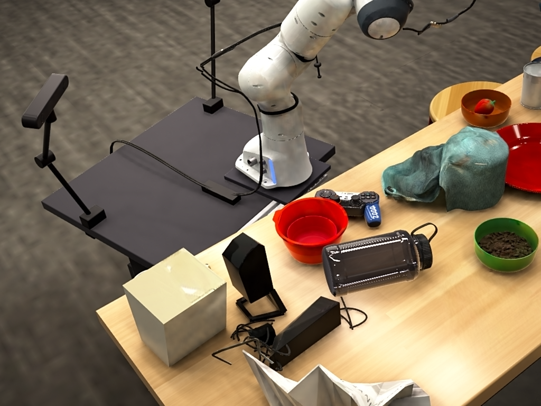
- What's the camera's distance to the dark container at (339, 261)? No need to be exact. Reply in plain English.
- I'd estimate 1.3 metres.
- Length of the straight line joining the black speaker at (249, 274) and the teal towel at (481, 148)? No need to be exact. Reply in plain English.
- I'd say 0.6 metres.
- How far off is the teal towel at (481, 148) from whoever took this picture? No need to be exact. Reply in plain English.
- It's 1.4 metres away.
- How much more depth does pixel (539, 372) have than the black speaker at (249, 274)? No need to be exact. Reply in plain English.
- About 1.0 metres further away.
- How far does pixel (265, 353) sit from the white box at (170, 322)? No need to be exact. Reply in plain English.
- About 0.2 metres, straight-line.
